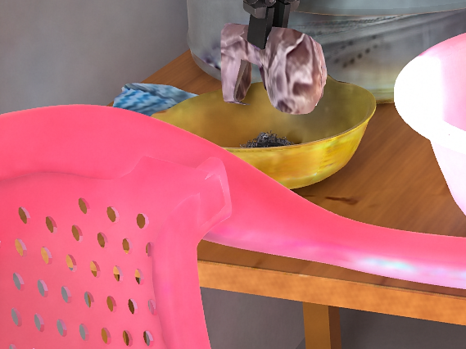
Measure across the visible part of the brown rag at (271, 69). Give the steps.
Actual size ≈ 6.1 cm
Opposite edges: (269, 99), (276, 27)
Size in the image = √((276 - 269)² + (99 - 27)²) = 72 px
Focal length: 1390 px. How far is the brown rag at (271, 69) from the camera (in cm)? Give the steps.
Depth = focal length · actual size / size in the image = 1390 · 6.1 / 72 = 117.8 cm
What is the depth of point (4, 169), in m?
0.719
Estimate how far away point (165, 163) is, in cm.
81.9
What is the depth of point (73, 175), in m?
0.774
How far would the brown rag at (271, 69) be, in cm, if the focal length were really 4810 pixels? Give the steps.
Depth = focal length · actual size / size in the image = 4810 · 6.1 / 72 = 407.5 cm
